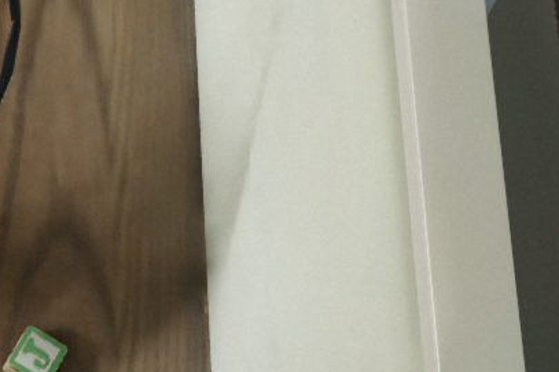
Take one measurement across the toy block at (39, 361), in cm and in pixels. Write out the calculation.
True span ≈ 3.0 cm
Edges: (15, 347), (54, 370)
Span in pixels = √((54 - 15)² + (370 - 347)²) = 45 px
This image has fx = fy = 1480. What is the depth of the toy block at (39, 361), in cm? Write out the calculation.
Depth = focal length × true span / span in pixels = 1480 × 3.0 / 45 = 98.7 cm
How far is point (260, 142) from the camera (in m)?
0.912
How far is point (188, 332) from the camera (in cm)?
101.5
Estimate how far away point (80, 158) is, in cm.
103.9
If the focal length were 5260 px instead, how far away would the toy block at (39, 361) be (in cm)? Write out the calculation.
Depth = focal length × true span / span in pixels = 5260 × 3.0 / 45 = 350.7 cm
